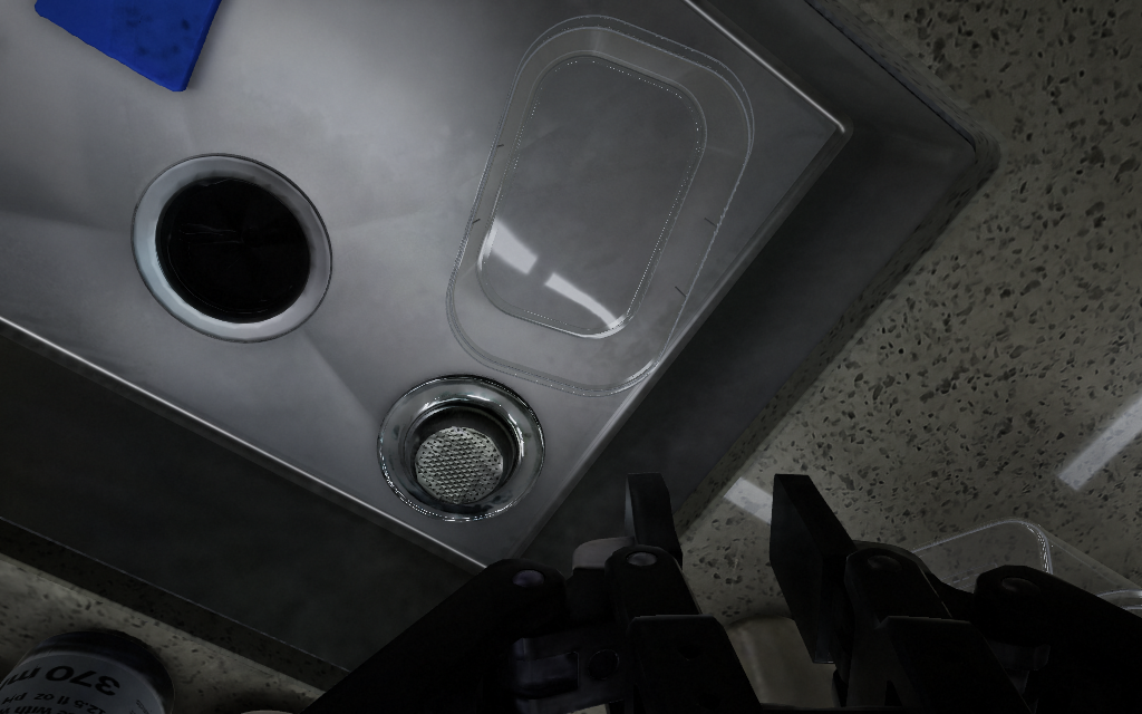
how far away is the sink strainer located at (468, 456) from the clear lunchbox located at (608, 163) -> 20.5 cm.
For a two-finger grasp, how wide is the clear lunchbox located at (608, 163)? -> 13.0 cm.
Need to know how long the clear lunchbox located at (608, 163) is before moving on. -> 19.6 cm.
